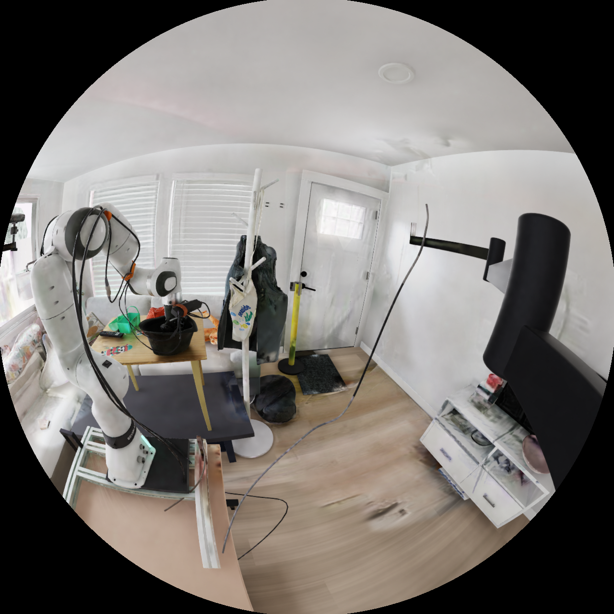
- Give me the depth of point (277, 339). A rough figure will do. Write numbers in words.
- Four feet.
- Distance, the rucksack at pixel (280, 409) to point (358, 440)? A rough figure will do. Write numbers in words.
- Two feet.
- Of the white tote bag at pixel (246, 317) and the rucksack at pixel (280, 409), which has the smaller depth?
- The white tote bag.
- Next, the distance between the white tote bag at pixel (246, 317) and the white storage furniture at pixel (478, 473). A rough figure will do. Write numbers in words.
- Six feet.
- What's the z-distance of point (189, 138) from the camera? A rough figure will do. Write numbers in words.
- Four feet.
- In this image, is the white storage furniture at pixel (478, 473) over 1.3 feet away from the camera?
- Yes.
